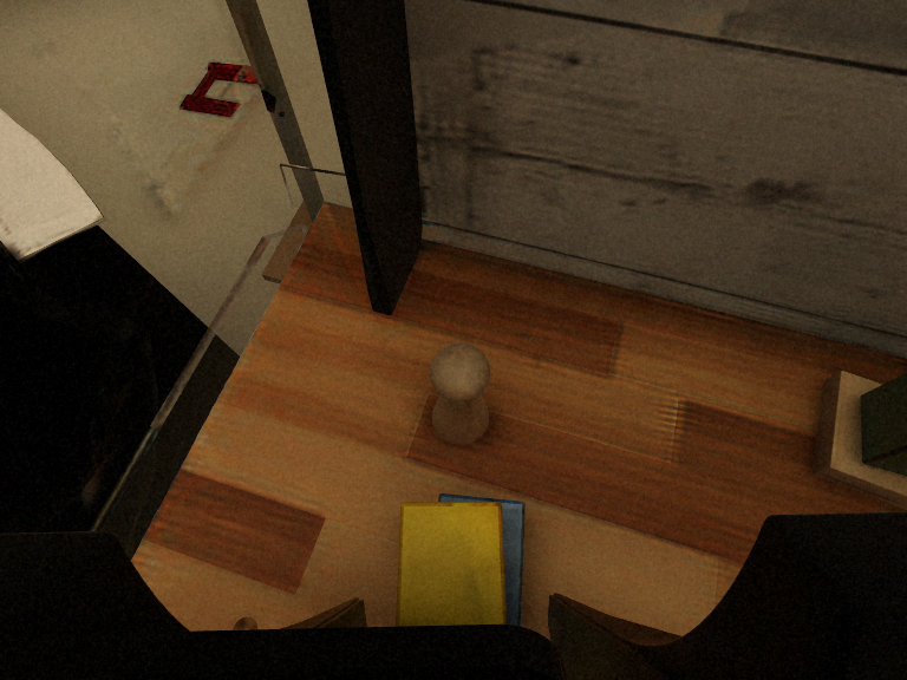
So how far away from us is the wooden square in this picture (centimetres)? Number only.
21.0
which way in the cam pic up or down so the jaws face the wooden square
up
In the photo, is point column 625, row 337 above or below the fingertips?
Above.
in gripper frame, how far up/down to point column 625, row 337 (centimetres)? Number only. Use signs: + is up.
3.8
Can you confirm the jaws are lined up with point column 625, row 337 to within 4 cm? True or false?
False.
